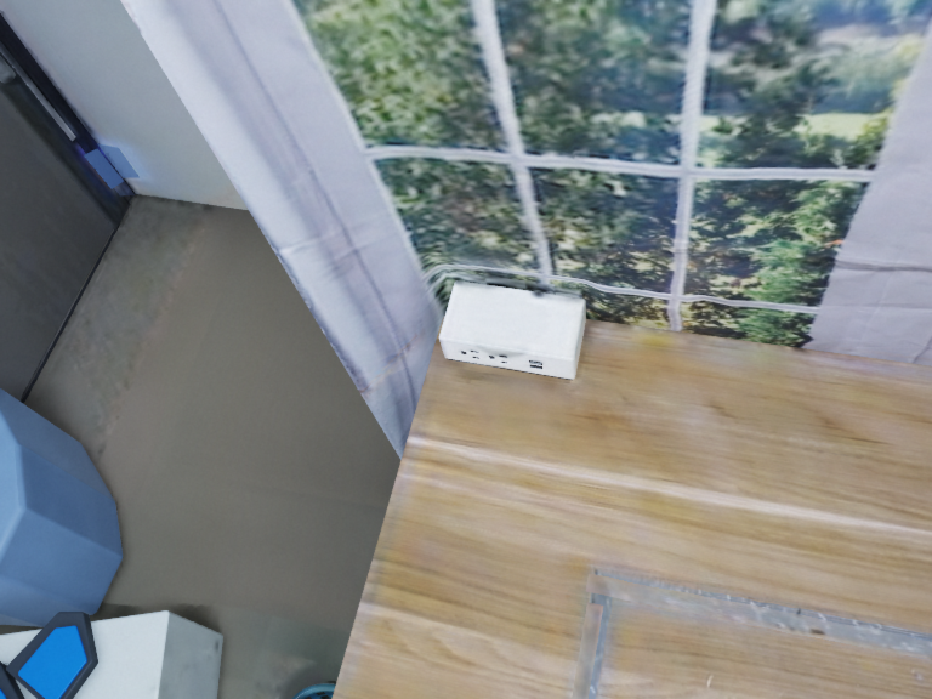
The camera sees the white box at a depth of thirty-three inches.
Along its longest axis, the white box measures six inches.
To grasp the white box, the gripper must open about three inches.
